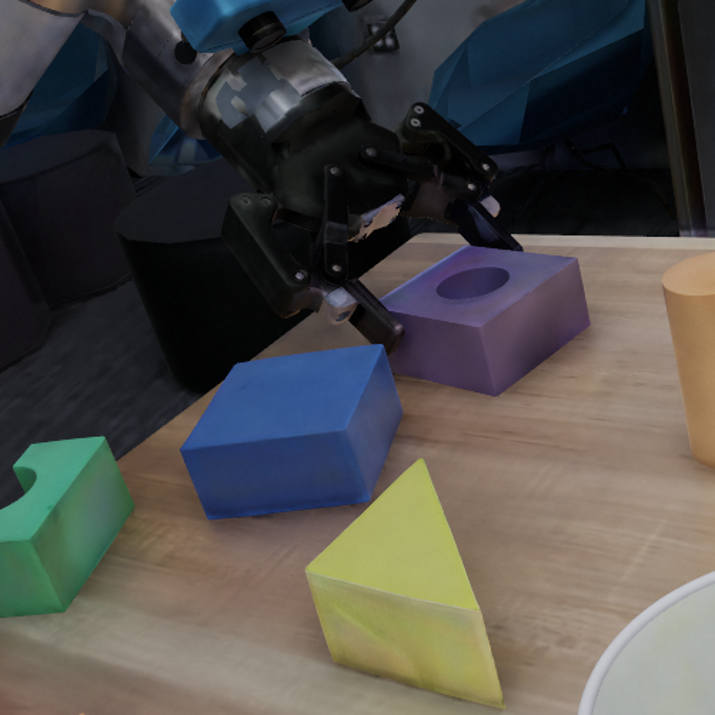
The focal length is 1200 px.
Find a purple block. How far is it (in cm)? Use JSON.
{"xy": [481, 307], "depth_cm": 56.5}
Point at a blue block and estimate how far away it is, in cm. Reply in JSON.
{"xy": [296, 403], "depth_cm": 51.7}
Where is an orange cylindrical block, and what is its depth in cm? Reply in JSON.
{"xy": [700, 287], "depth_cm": 44.0}
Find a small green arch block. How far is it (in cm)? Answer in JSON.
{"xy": [67, 524], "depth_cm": 49.4}
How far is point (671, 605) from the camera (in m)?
0.226
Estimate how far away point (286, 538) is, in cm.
49.8
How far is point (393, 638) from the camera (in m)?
0.394
